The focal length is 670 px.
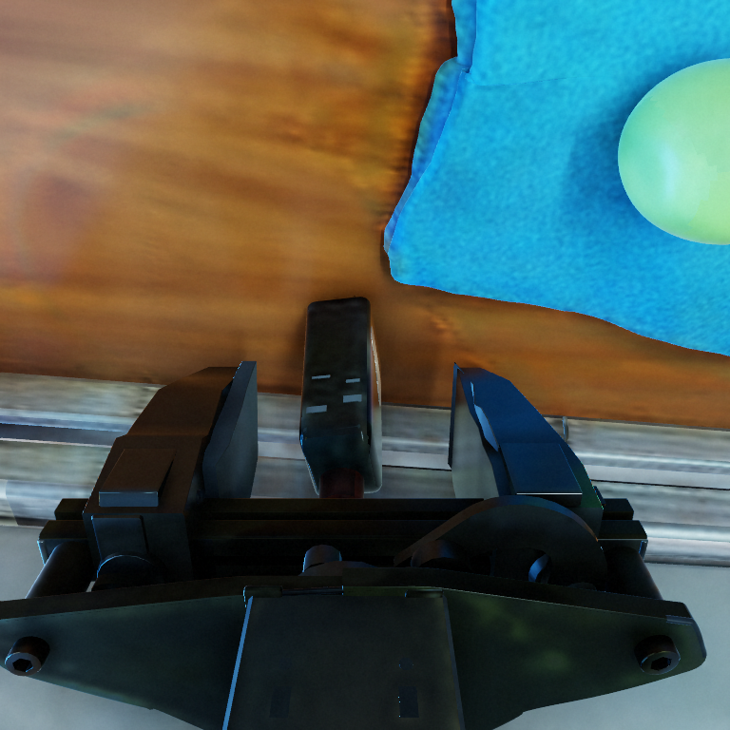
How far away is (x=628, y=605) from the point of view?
0.310ft

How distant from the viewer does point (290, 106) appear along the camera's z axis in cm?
13.2

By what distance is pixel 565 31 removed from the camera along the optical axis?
0.376 feet

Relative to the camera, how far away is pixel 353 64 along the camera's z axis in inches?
4.98

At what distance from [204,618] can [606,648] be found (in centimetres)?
5.7

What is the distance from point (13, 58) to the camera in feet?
0.412

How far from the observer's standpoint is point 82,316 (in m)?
0.169

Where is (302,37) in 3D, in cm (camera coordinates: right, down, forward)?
(-1.1, -6.0, 12.3)

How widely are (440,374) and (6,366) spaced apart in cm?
11.7

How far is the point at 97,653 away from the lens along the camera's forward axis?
0.097m

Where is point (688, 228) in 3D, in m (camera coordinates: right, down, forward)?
(0.053, -0.022, 0.110)

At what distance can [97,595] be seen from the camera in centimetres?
9.5

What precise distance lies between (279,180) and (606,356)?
9.7cm

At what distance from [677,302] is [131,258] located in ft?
0.413

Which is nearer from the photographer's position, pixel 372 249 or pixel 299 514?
pixel 299 514

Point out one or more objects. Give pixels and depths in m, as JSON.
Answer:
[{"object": "small black bottle", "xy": [333, 425], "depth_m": 0.137}]

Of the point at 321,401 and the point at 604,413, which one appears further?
the point at 604,413
